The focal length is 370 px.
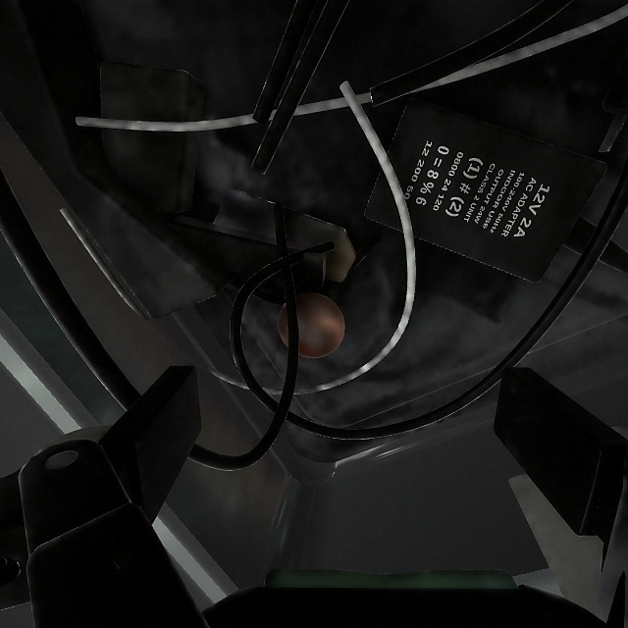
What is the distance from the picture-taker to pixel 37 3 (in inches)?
5.79

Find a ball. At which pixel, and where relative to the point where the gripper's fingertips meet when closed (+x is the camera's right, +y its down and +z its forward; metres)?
(312, 327), offset (-0.009, -0.014, 0.050)

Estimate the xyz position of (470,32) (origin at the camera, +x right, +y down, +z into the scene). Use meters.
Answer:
(0.068, -0.123, 0.160)

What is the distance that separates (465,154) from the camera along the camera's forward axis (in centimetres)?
14.7

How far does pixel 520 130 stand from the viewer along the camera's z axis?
171mm

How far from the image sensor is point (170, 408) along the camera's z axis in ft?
0.277

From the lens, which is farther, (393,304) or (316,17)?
(393,304)

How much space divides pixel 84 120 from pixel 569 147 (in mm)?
215

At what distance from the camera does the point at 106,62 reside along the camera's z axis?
164 mm

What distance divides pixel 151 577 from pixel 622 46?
23.5 cm

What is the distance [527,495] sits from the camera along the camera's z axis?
17.4 centimetres

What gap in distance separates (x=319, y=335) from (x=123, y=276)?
0.097 m

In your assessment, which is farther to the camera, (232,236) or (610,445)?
(232,236)

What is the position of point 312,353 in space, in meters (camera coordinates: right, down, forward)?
(-0.001, 0.019, 0.176)

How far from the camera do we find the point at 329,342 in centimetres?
17.3

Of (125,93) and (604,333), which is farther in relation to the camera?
(604,333)

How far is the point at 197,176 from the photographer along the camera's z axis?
7.73 inches

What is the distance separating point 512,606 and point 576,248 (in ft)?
0.511
